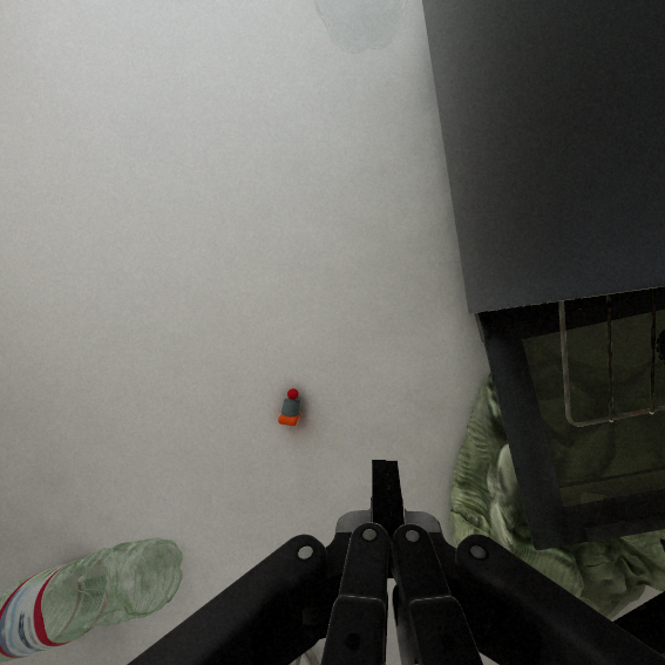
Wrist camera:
| Up/down (gripper camera) from the gripper's centerline to the surface at 224,262 | Up. |
| offset from gripper axis to the surface at 402,282 | Right: 20 millimetres and up: 93 millimetres. |
| side shift to align with the surface at 224,262 | Left: 125 millimetres. |
| the surface at 82,423 side relative to gripper (left/right) | Left. |
